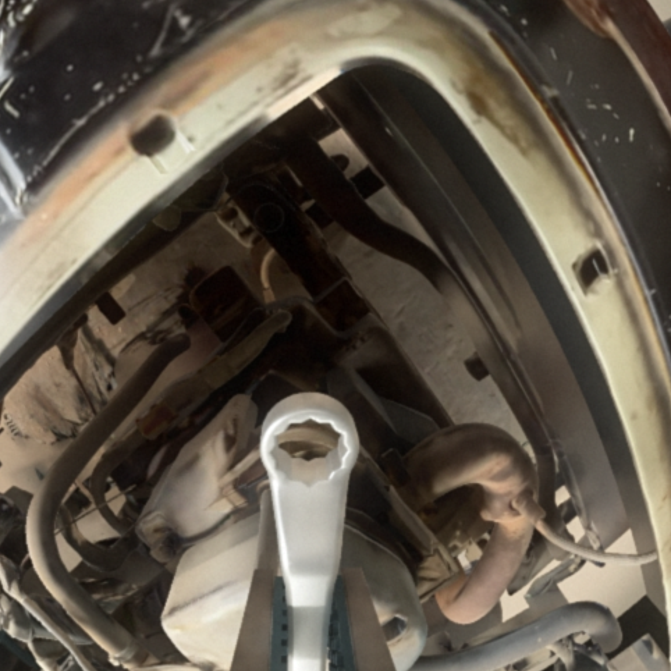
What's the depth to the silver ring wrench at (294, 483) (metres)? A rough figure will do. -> Maybe 0.08 m.
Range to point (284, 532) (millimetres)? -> Approximately 75 mm.
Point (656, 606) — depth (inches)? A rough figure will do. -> Its depth is about 21 in.
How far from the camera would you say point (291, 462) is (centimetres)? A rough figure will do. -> 8 cm, roughly.
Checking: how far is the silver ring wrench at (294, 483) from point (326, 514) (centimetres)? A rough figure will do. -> Approximately 1 cm.
